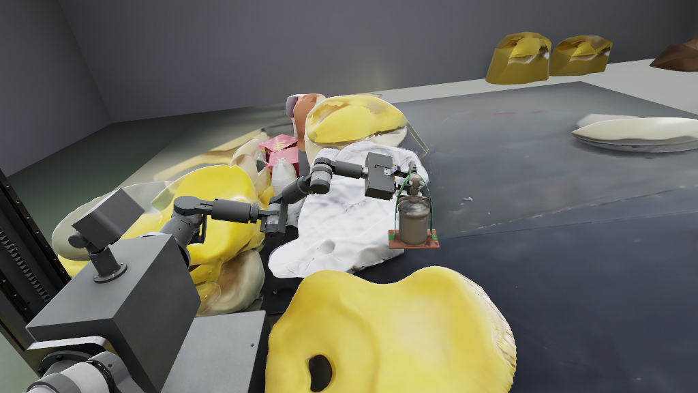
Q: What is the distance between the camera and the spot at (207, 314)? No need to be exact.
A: Around 1.6 meters.
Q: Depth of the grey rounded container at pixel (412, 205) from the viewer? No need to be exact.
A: Around 1.1 meters.
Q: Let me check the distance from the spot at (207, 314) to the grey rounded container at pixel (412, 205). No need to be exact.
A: Around 1.1 meters.
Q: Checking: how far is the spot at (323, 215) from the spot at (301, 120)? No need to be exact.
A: Around 1.1 meters.
